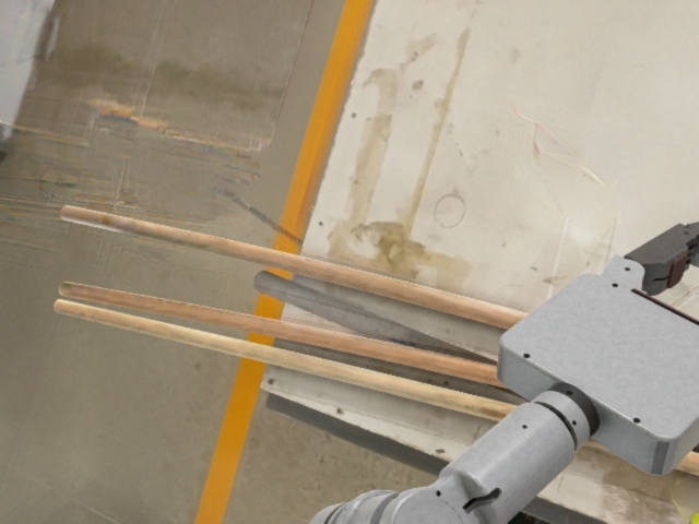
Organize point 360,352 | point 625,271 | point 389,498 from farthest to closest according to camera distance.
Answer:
point 360,352, point 625,271, point 389,498

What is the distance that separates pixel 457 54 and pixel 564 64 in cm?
13.6

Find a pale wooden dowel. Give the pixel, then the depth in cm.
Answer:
(427,396), 110.5 cm

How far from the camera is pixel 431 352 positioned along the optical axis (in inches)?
44.08

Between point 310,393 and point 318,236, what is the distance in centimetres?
19.1

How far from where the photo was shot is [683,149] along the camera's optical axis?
40.36 inches

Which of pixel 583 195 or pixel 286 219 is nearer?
pixel 583 195

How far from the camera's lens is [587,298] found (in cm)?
82.8

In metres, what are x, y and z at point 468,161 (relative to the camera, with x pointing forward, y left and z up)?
(1.159, -0.134, 0.114)

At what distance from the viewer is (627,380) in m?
0.752

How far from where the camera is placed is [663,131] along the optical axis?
1.040 meters

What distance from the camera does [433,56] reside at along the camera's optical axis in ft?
3.974

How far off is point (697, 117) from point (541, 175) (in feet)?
0.559

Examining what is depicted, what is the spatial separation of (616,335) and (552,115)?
38.6 cm

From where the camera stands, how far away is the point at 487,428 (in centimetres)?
108.4

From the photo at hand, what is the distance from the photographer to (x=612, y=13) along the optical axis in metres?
1.095

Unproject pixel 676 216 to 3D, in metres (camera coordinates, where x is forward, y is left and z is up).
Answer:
(1.016, -0.324, 0.045)

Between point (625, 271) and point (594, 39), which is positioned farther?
point (594, 39)
